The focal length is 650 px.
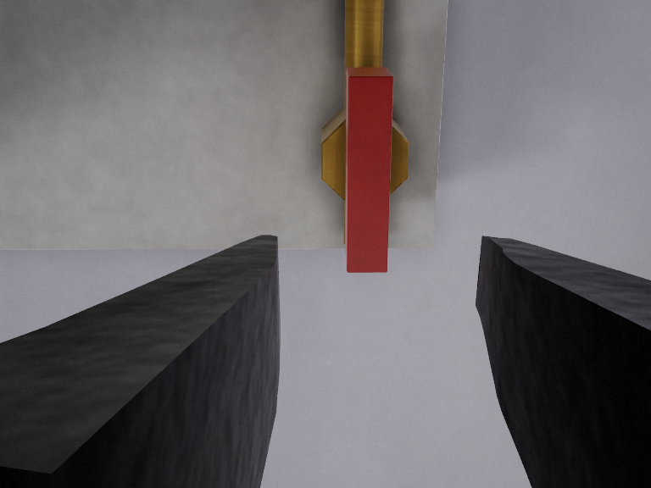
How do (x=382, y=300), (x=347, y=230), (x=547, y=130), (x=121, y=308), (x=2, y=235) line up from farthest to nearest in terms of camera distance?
(x=382, y=300) → (x=547, y=130) → (x=2, y=235) → (x=347, y=230) → (x=121, y=308)

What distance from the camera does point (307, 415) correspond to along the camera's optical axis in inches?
9.19

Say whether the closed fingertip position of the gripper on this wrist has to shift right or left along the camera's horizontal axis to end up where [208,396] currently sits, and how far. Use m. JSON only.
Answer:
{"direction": "left", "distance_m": 0.016}

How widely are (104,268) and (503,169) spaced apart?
13.0 cm

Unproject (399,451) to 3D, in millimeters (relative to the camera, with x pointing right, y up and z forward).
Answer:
(27, -76, 239)

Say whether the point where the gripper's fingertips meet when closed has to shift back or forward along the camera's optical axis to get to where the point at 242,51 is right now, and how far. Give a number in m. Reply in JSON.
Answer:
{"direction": "forward", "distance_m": 0.057}

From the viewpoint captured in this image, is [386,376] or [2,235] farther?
[386,376]

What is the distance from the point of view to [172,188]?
0.505 ft

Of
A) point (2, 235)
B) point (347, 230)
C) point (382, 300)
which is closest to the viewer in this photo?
point (347, 230)

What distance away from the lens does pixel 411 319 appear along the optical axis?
219 millimetres

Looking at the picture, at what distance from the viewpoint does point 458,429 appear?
9.27 inches

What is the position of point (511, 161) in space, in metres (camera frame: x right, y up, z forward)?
(0.057, 0.025, 0.199)

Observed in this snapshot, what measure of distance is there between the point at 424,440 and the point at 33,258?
149mm

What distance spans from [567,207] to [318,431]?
0.380ft

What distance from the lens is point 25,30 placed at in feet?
0.462

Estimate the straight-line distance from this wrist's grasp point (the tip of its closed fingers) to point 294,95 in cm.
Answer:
7.3

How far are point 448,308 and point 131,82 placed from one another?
0.410ft

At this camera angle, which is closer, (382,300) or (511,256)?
(511,256)

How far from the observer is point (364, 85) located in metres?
0.116

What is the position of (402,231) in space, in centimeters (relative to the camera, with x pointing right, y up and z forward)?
(1.9, 0.3, 15.8)

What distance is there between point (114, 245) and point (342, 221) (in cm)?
5.6

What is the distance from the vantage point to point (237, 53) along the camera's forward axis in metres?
0.143

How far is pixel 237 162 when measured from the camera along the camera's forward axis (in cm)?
15.1

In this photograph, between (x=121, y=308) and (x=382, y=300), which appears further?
(x=382, y=300)

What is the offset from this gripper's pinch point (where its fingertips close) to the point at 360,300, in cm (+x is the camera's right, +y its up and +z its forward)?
(0.4, -1.3, 13.1)

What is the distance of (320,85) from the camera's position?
0.145 meters

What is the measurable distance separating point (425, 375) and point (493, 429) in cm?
3.5
